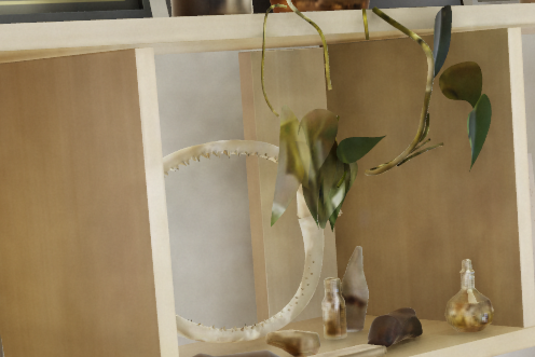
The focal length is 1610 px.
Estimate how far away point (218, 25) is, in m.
1.144
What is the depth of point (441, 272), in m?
1.444
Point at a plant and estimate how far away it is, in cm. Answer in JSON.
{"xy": [306, 147], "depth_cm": 114.4}
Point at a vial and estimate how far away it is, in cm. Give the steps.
Pixel: (332, 293)
Endpoints: (331, 277), (335, 339)
Span in pixels = √((335 − 331)² + (339 − 277)²) = 62 px
Real span ≈ 5.4 cm
Distance = focal length × real span / span in pixels = 1610 × 5.4 / 62 = 140.2 cm
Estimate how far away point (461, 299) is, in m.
1.368
